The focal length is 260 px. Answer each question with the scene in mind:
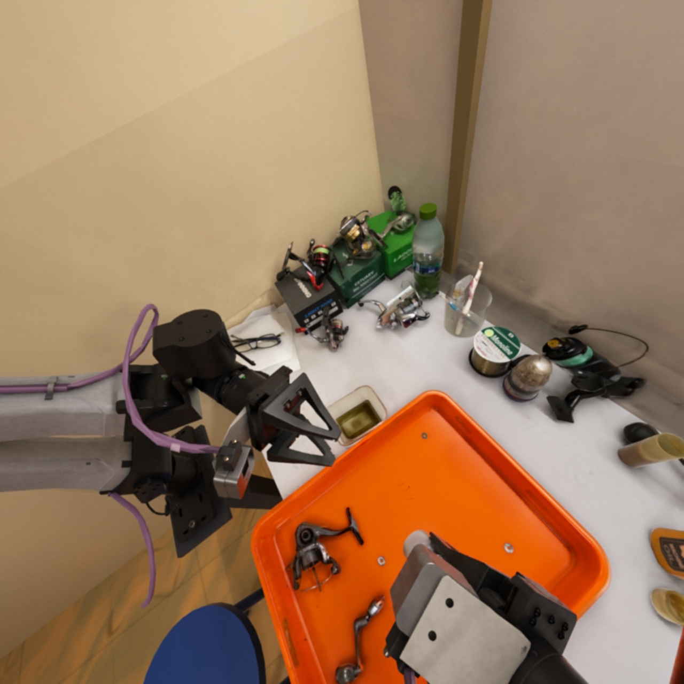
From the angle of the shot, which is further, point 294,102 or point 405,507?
point 294,102

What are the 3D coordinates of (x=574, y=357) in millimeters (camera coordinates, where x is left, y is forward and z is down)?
(-330, 372, 22)

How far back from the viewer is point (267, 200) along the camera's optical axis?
57.2 centimetres

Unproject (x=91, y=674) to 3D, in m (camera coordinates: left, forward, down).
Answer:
(0.958, 1.003, 1.273)

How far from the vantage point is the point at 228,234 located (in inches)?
22.50

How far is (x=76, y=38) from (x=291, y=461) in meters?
0.593

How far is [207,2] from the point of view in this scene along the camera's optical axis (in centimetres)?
36.8

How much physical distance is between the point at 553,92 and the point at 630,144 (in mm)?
109

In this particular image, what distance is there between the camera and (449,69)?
0.402 m

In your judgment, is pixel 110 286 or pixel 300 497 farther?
pixel 110 286

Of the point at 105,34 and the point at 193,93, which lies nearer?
the point at 105,34

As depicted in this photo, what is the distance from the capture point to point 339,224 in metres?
0.711

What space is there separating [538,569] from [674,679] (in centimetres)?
30.0

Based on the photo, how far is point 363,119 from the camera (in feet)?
1.897

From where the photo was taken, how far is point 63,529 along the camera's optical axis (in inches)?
33.30

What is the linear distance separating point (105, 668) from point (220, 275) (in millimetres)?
1584

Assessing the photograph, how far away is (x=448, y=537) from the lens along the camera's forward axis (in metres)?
0.390
